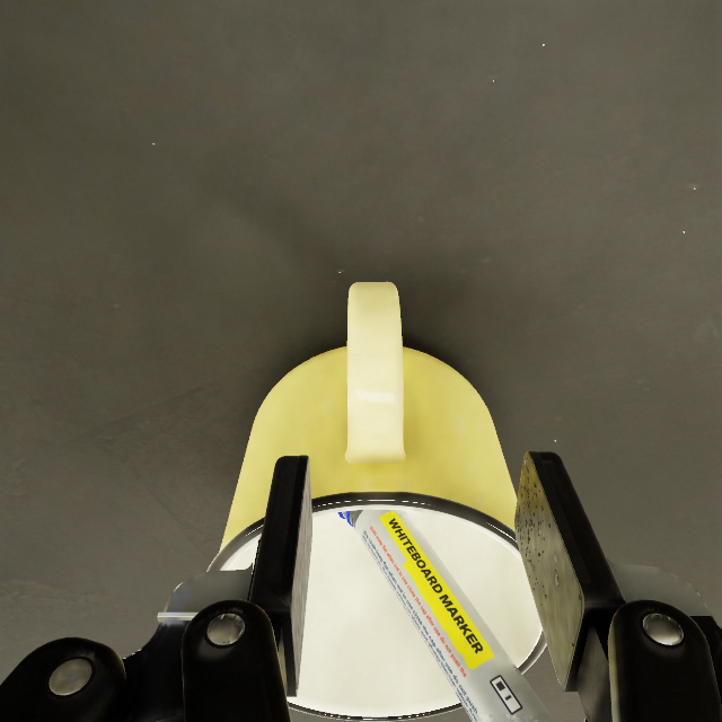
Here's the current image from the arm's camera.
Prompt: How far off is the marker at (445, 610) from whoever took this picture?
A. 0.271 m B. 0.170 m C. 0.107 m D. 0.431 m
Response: B.

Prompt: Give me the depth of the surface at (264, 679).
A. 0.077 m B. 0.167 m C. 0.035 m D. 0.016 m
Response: A.

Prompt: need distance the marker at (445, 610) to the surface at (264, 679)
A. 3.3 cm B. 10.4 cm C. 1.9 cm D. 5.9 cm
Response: B.

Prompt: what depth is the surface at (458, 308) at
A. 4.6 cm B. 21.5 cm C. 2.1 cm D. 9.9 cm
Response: B.

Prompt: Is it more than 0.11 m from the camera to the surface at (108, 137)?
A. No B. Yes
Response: B.

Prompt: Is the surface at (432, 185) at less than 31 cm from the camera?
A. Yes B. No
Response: A.

